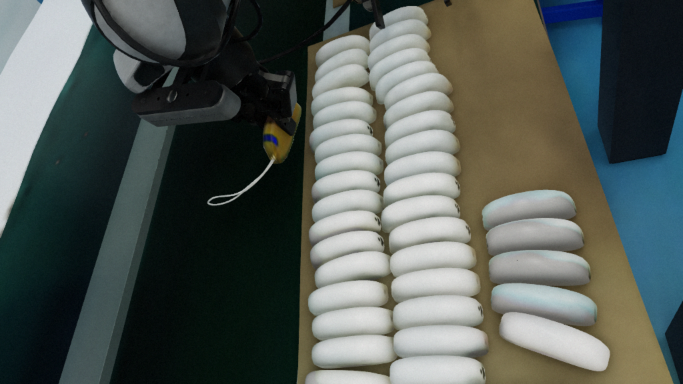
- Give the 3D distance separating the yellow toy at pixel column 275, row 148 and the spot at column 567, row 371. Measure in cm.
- roughly 41.0 cm
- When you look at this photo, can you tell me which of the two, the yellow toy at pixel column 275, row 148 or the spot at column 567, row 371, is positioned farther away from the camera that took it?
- the yellow toy at pixel column 275, row 148
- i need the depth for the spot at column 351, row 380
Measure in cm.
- roughly 47.5 cm
